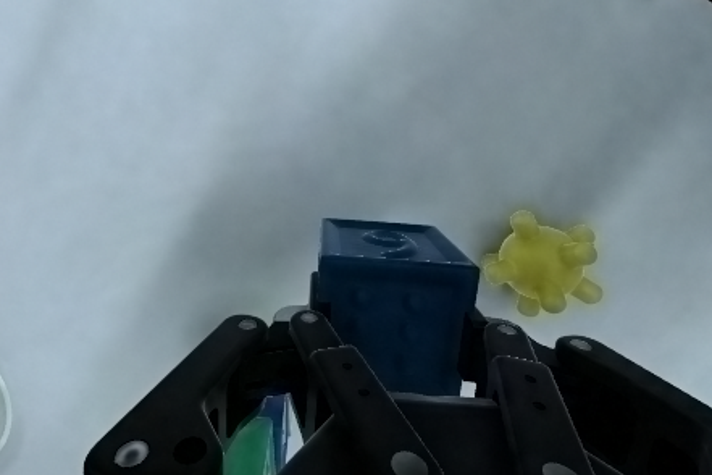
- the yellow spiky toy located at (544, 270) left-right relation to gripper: Right.
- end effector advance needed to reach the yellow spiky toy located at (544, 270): 7.8 cm.
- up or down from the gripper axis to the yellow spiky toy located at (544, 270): Down.
